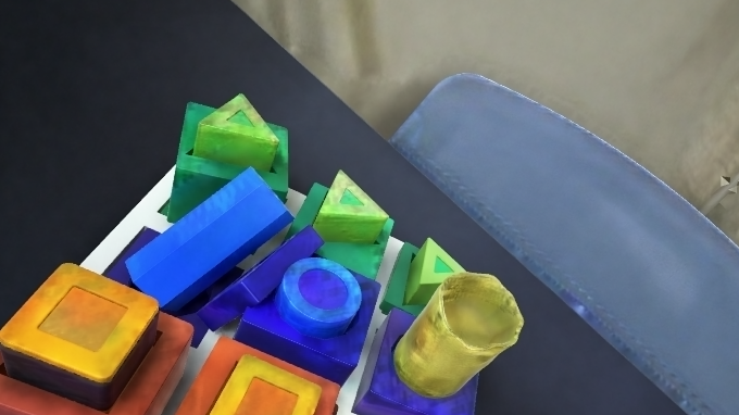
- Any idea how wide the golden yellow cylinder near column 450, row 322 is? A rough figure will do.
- About 0.04 meters
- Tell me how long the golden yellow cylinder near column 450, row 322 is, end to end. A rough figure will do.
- About 0.07 meters
